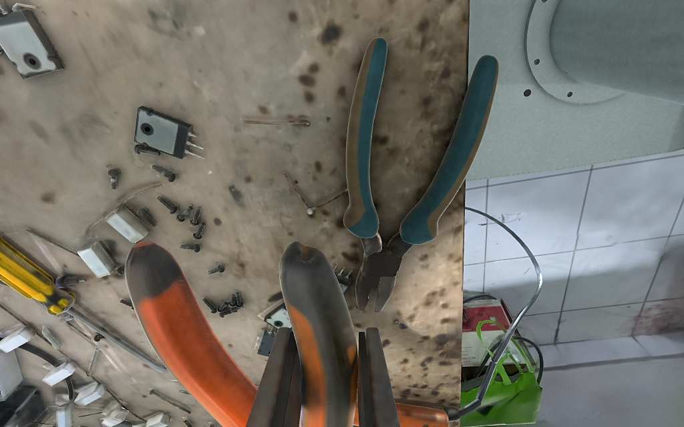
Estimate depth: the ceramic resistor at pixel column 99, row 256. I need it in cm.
About 22.1cm.
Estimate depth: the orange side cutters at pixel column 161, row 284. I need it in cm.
About 9.8cm.
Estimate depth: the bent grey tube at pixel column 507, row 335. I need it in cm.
About 36.3cm.
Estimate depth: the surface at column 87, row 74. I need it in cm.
About 17.0cm.
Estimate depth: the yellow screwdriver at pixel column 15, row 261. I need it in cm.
About 22.1cm.
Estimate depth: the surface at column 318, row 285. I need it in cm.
About 8.3cm.
